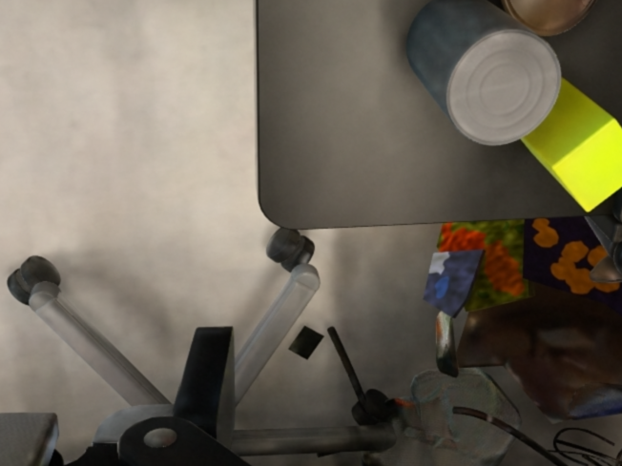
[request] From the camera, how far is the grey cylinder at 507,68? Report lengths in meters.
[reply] 0.277 m
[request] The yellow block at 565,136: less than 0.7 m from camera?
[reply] yes
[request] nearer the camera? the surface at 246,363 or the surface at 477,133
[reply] the surface at 477,133
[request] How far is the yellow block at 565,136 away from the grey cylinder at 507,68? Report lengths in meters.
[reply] 0.048 m
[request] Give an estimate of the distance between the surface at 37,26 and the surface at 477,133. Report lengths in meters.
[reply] 0.853 m
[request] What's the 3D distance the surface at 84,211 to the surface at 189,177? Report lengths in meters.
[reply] 0.162 m
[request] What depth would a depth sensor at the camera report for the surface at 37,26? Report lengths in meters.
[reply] 0.999 m
